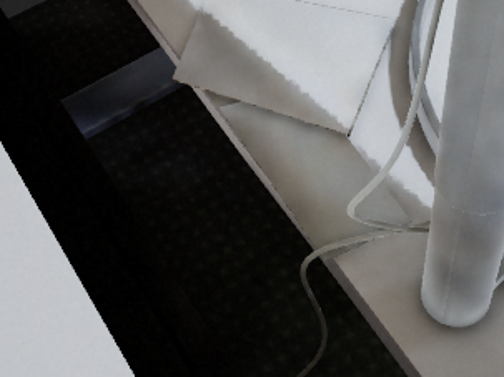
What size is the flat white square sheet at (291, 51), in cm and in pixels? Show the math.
Real size: about 15.0 cm
Edge pixels: (196, 21), (373, 78)
Size in pixels = sqrt((373 - 196)^2 + (78 - 21)^2) = 186 px
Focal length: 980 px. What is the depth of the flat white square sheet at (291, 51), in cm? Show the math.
Depth = focal length * real size / size in pixels = 980 * 15.0 / 186 = 79.0 cm
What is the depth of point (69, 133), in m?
1.572
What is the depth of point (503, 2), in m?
0.383
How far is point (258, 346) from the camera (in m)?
1.446
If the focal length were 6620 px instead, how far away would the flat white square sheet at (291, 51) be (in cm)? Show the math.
Depth = focal length * real size / size in pixels = 6620 * 15.0 / 186 = 533.9 cm
